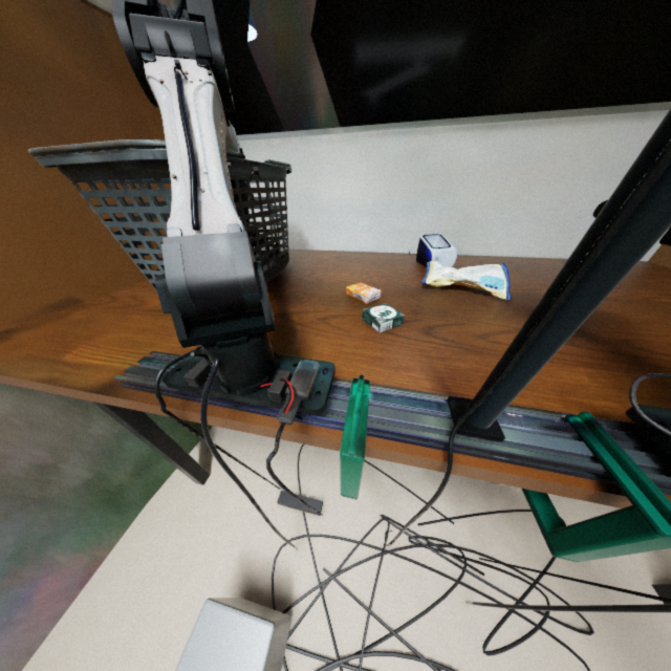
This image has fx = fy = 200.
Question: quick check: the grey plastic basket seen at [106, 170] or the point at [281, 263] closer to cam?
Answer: the grey plastic basket seen at [106, 170]

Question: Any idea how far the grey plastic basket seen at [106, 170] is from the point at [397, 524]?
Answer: 114.8 cm

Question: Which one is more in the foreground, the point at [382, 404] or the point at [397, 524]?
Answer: the point at [382, 404]

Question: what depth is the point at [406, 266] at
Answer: 68.9 cm

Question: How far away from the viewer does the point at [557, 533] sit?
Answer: 20.9 cm

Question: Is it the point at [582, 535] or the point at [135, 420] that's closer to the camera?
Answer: the point at [582, 535]

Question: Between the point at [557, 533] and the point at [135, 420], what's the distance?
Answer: 84.6 cm

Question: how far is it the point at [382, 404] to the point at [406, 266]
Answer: 58.7 cm

